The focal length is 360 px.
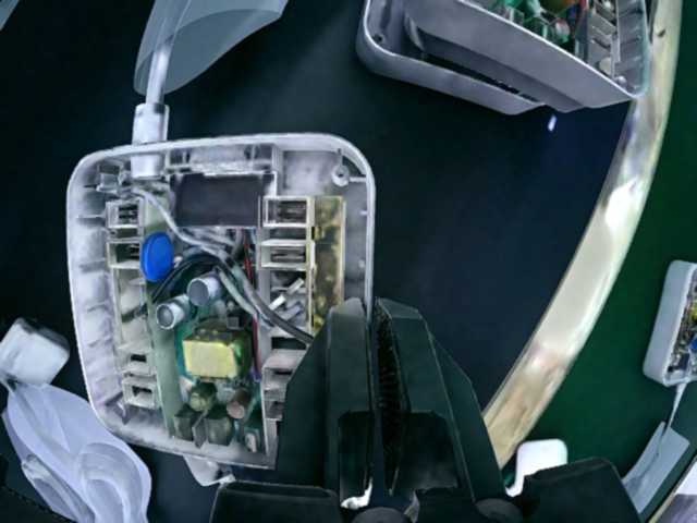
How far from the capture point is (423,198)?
171 millimetres

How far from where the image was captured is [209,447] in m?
0.11

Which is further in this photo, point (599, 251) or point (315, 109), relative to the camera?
point (599, 251)

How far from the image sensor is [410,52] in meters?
0.15

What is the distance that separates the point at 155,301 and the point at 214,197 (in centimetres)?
3.8

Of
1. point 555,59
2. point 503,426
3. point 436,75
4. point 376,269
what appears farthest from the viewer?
point 503,426

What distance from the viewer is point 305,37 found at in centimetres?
15.1

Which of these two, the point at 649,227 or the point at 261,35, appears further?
the point at 649,227

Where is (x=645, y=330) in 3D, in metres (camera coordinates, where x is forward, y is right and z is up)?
(0.216, 0.238, -0.055)

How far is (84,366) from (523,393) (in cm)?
22.6

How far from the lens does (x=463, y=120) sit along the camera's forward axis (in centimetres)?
16.8

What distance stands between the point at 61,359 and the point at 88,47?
167 mm

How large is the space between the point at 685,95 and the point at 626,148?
13.5 cm

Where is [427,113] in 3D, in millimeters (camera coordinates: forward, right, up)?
(165, 39, 73)

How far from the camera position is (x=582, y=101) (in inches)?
4.47

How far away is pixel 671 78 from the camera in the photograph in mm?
182

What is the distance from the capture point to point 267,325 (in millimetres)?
101
